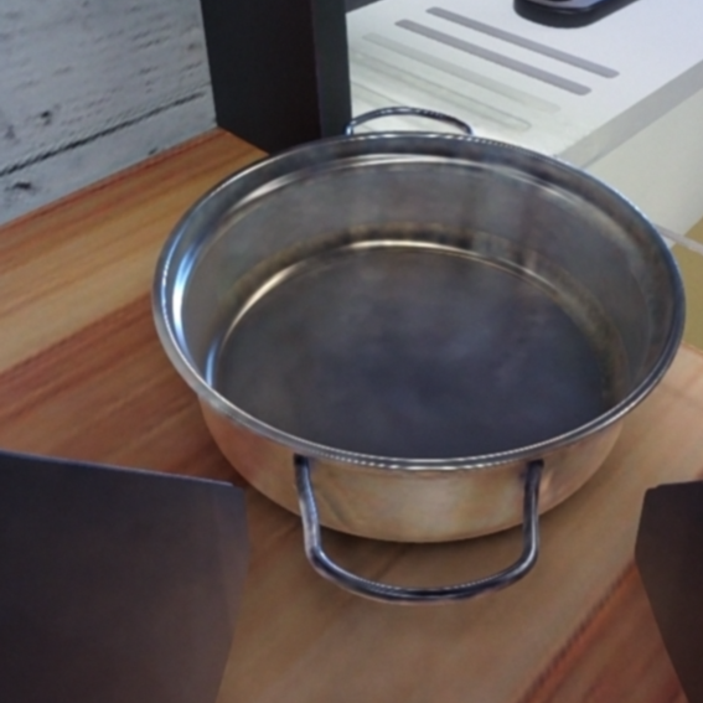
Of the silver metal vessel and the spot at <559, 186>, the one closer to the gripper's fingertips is the silver metal vessel.
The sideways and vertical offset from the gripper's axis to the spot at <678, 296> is 0.044 meters to the right and 0.007 meters up.
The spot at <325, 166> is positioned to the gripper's left.
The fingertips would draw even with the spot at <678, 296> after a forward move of 0.049 meters.
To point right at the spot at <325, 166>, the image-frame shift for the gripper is up.
